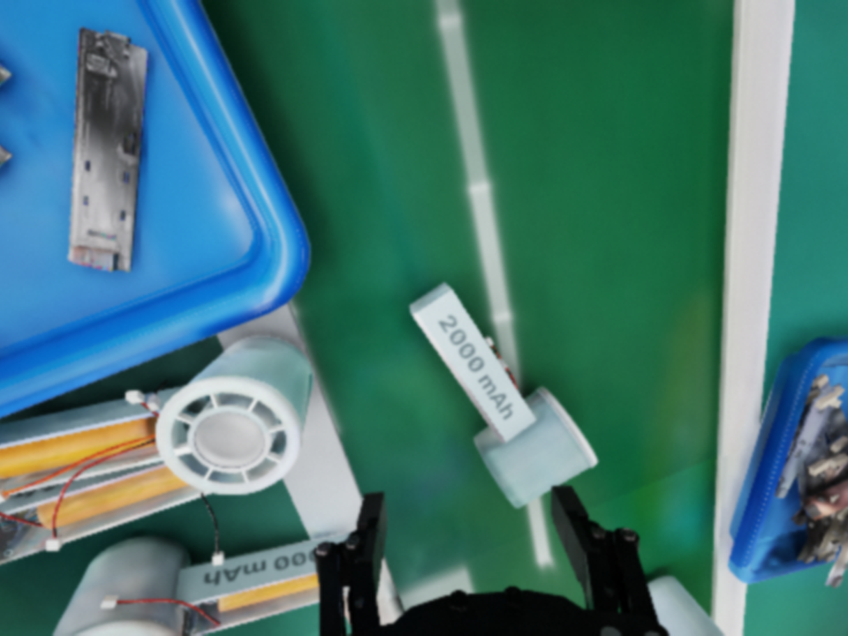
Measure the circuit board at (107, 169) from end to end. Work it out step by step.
Actual size ≈ 9.4 cm
Endpoints: (103, 269), (114, 32)
Apparent size = √((114 − 103)² + (269 − 32)²) = 237 px
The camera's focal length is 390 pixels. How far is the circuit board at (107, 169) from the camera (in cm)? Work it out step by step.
Distance = focal length × actual size ÷ apparent size = 390 × 9.4 ÷ 237 = 15.5 cm
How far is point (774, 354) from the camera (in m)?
0.325
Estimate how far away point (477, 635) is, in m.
0.102
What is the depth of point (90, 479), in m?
0.189
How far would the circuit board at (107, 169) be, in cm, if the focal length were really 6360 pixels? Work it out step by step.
Distance = focal length × actual size ÷ apparent size = 6360 × 9.4 ÷ 237 = 252.3 cm
